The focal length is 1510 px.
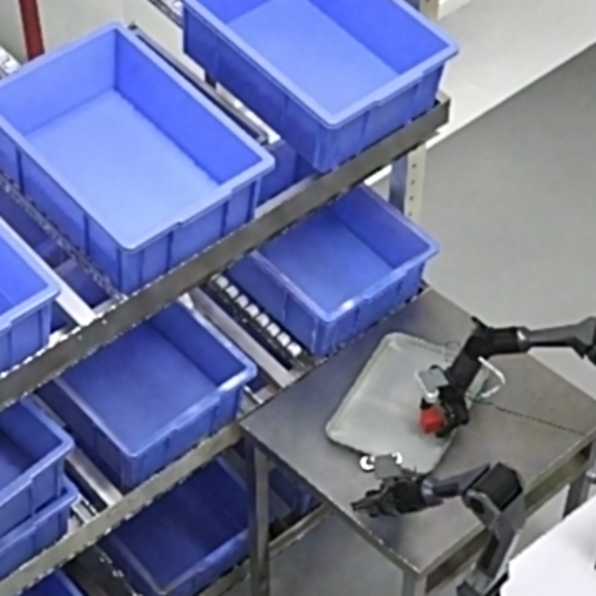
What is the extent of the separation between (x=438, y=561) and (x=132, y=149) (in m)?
1.044

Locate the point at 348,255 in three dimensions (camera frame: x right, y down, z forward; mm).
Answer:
(121, -101, 3657)

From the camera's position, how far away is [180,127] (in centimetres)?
303.1

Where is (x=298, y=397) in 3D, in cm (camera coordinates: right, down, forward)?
(0.2, 22.0, 334.7)

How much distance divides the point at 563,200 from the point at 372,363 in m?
1.784

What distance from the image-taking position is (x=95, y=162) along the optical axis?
3028 millimetres

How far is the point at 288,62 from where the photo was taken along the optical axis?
3250mm

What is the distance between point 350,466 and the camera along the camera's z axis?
3209 mm

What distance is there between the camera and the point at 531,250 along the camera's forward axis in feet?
15.808

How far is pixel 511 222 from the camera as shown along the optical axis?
4.910 metres

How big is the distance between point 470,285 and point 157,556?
1.499m

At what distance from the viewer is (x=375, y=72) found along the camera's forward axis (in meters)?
3.256

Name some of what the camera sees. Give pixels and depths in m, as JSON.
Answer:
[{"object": "blue bin", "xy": [170, 182], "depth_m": 3.015}]

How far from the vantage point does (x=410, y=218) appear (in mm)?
3612

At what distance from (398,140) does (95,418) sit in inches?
33.48
